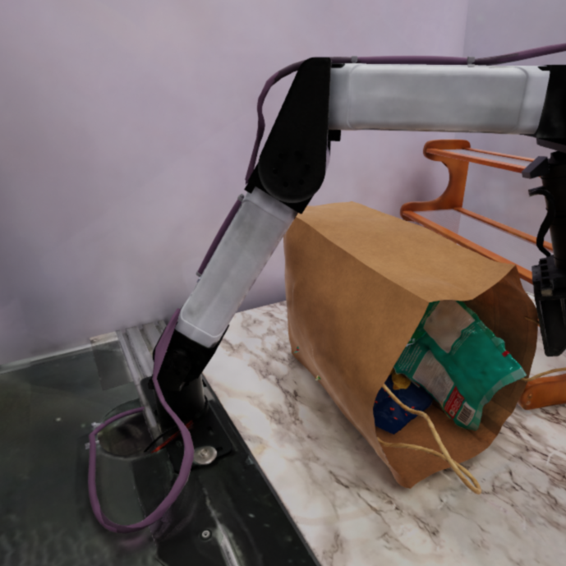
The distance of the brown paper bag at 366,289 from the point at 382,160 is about 23.7 inches.
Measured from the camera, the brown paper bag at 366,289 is 17.4 inches away.
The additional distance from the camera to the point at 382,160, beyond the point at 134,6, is 12.3 inches.
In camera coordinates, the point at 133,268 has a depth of 30.7 inches.
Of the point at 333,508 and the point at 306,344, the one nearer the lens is the point at 333,508.
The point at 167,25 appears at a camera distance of 26.4 inches.
